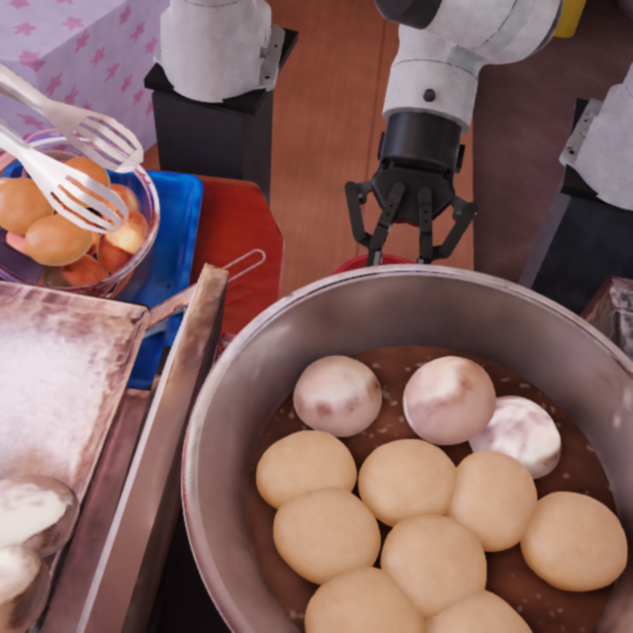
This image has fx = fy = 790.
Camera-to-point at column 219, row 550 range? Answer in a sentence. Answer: The point at column 219, row 550 lies at roughly 54.0 cm from the camera.
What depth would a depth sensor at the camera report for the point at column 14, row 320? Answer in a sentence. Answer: The point at column 14, row 320 has a depth from the camera of 84.3 cm.
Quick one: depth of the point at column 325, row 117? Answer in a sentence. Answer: The scene depth at the point at column 325, row 117 is 230.8 cm.
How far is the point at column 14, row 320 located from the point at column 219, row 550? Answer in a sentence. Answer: The point at column 219, row 550 lies at a distance from the point at column 14, row 320 of about 42.6 cm.
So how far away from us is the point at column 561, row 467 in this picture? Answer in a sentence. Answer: The point at column 561, row 467 sits 63.9 cm from the camera.
